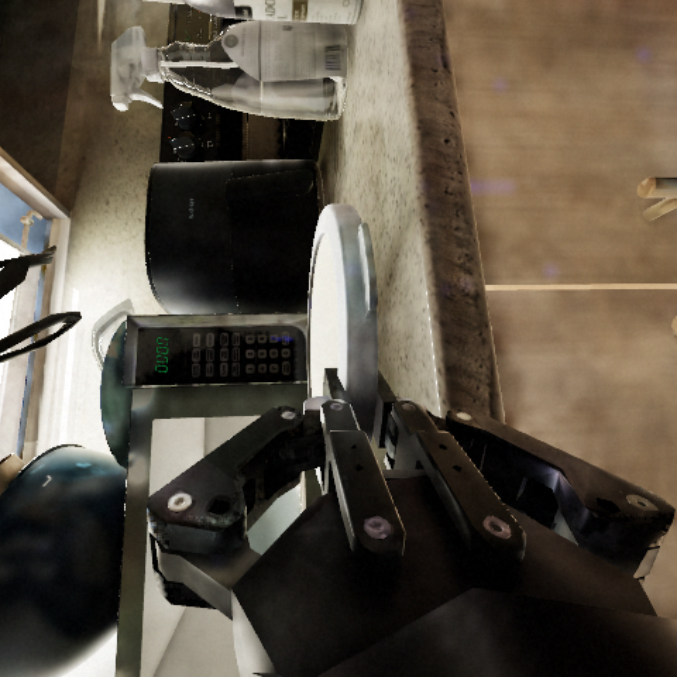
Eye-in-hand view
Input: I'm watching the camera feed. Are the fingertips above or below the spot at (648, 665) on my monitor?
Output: Above.
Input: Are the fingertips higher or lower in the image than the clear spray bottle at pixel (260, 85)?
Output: Lower.
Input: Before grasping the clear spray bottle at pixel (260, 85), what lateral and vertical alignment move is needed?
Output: 61 millimetres to the left / 229 millimetres up.
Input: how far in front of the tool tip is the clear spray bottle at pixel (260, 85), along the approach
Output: Roughly 294 millimetres.
